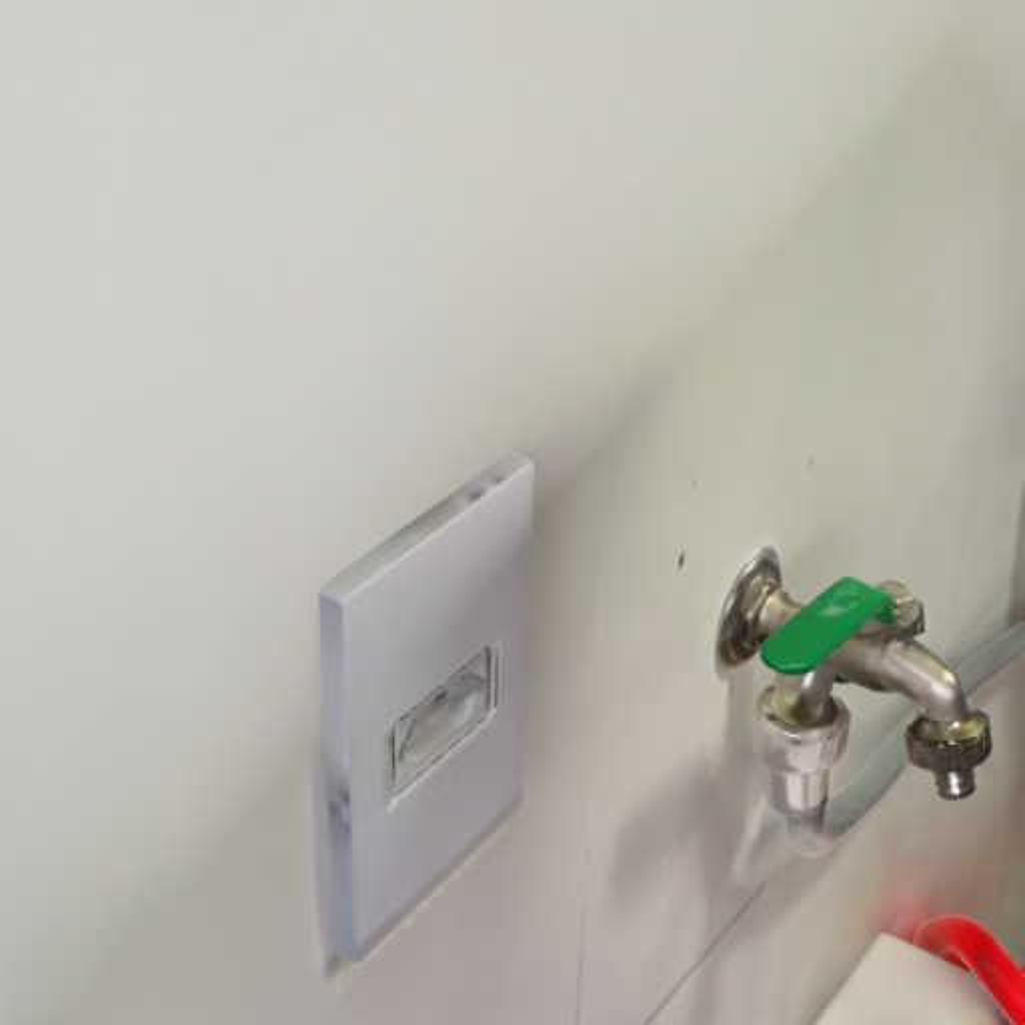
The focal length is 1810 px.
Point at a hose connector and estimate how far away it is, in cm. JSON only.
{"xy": [803, 769], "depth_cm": 65.8}
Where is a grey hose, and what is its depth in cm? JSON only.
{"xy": [823, 835], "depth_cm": 69.8}
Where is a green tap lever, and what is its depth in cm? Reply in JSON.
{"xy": [845, 607], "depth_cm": 57.2}
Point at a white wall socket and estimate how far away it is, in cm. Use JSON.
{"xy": [401, 821], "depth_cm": 47.3}
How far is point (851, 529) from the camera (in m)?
0.72
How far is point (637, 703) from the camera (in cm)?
59.9
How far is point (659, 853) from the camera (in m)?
0.66
